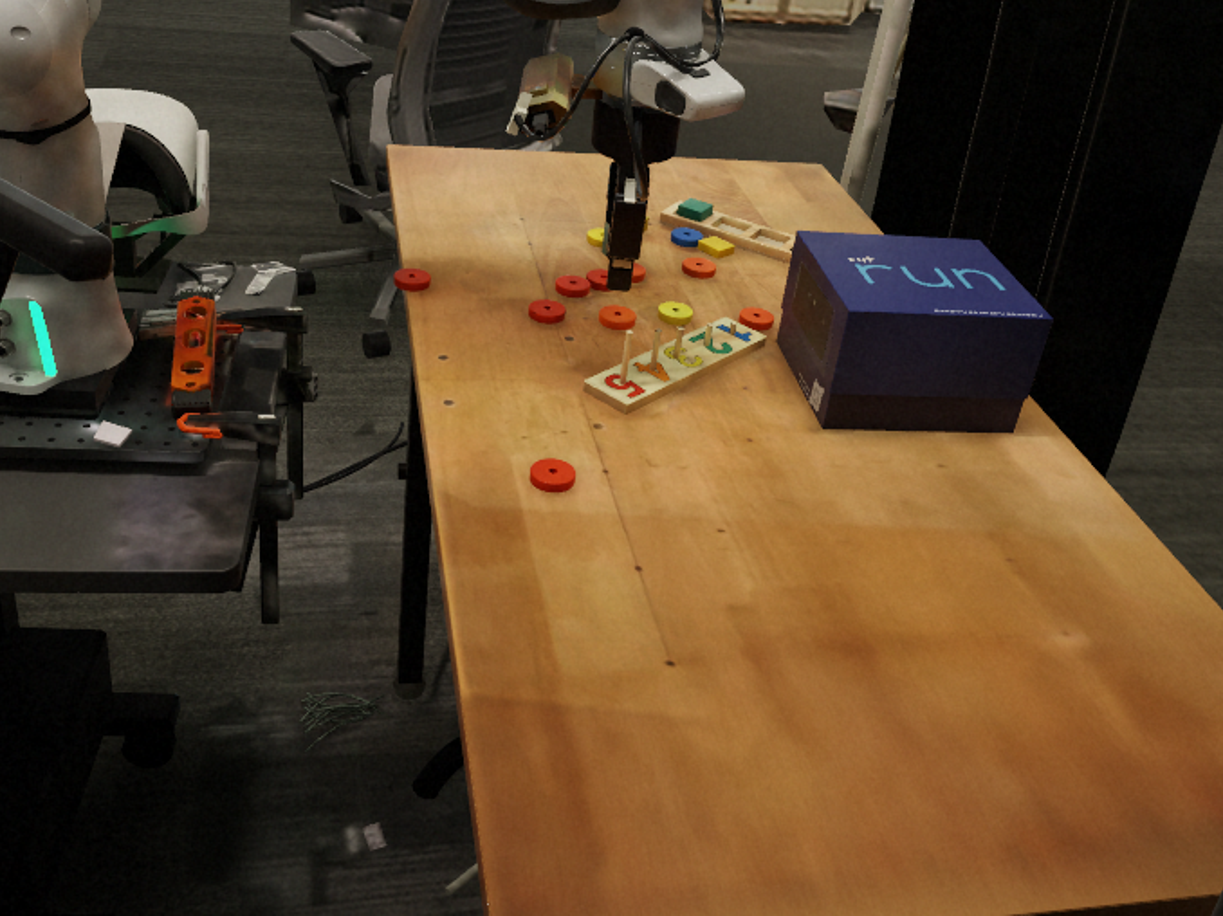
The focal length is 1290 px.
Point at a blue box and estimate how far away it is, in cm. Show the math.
Location: (848, 330)
Opposite edges: (782, 310), (1051, 324)
Size in the image = sqrt((1051 - 782)^2 + (324 - 310)^2) = 269 px
True size ≈ 25.1 cm
Depth = focal length * true size / size in the image = 1290 * 25.1 / 269 = 120.4 cm
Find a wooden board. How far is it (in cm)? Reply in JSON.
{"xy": [772, 240], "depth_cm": 151.6}
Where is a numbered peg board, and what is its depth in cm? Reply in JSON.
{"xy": [670, 372], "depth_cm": 119.5}
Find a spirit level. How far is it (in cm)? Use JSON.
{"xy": [201, 323], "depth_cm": 132.9}
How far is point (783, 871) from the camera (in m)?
0.730
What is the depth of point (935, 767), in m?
0.815
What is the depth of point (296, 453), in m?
1.505
